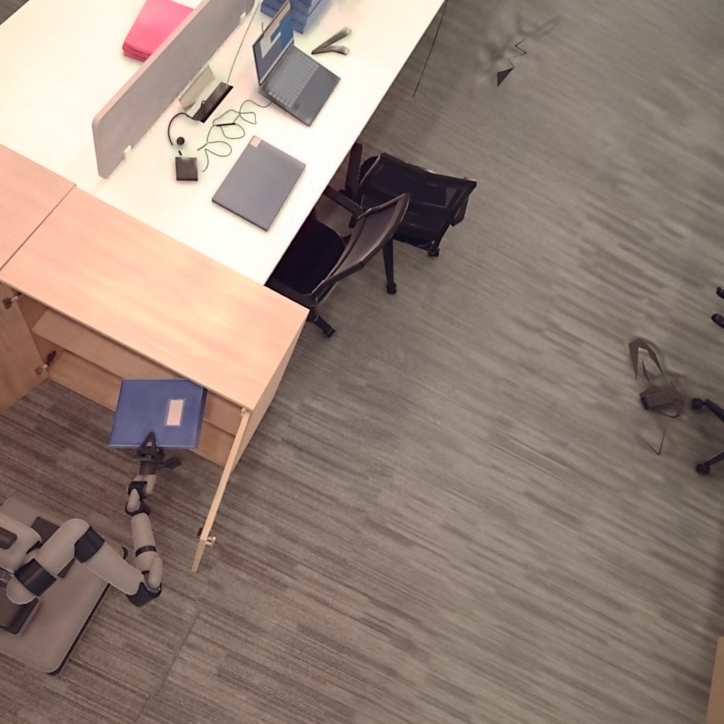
Prompt: Quick one: depth of the cabinet door at (198, 556)?
(a) 3.26 meters (b) 6.72 meters (c) 4.68 meters (d) 2.28 meters
Response: d

Prompt: What's the depth of the blue folder at (182, 397) in this frame?
(a) 2.30 meters (b) 4.45 meters
Response: a

Prompt: At what distance from the camera does pixel (260, 294) appear?
(a) 1.08 meters (b) 2.29 meters
Response: b

Prompt: Tell me how far into the scene the grey closed laptop at (258, 187) sits, measured from the camera.
(a) 4.81 meters (b) 2.61 meters
Response: b

Prompt: between pixel (54, 222) and pixel (267, 90) which is further from camera
(a) pixel (54, 222) (b) pixel (267, 90)
Response: b

Prompt: Which is more close to camera, pixel (55, 176) or pixel (51, 9)?
(a) pixel (55, 176) (b) pixel (51, 9)
Response: a

Prompt: How far does the camera sit from pixel (67, 387)?
(a) 2.88 meters (b) 1.31 meters
Response: a

Prompt: What's the z-distance of pixel (38, 376) from the camera?
(a) 2.75 meters (b) 5.98 meters
Response: a

